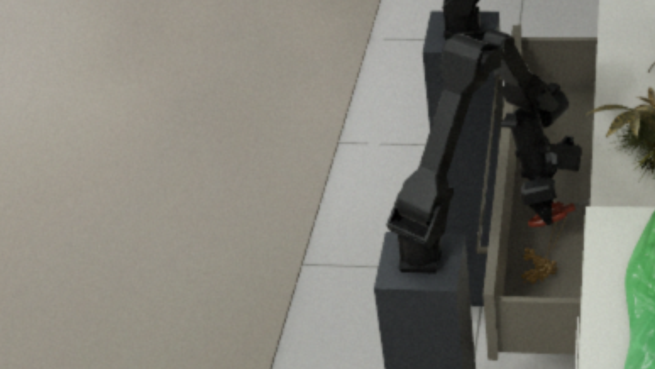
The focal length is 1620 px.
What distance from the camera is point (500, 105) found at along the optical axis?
3.36 meters

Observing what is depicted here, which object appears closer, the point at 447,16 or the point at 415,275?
the point at 415,275

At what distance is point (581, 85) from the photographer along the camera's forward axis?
11.049 ft

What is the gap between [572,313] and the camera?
2.76 metres

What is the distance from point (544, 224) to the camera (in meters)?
2.95

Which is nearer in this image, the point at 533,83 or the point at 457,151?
the point at 533,83

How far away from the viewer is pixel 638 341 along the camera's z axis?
2315mm

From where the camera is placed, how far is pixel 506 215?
9.863 ft

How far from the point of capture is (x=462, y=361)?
2.83 meters

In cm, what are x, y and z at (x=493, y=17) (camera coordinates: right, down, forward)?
(33.5, -33.7, 327.7)

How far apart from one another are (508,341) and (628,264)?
427 mm

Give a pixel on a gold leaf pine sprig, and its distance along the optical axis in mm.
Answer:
(637, 121), 2895 mm

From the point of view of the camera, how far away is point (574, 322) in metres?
2.77

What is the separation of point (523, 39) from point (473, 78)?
718 millimetres

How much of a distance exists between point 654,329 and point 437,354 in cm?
58.4

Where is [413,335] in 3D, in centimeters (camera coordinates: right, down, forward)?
(14.9, 26.2, 279.8)

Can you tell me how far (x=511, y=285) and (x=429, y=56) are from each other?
52.6 centimetres

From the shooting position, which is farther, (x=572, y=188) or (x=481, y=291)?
(x=481, y=291)
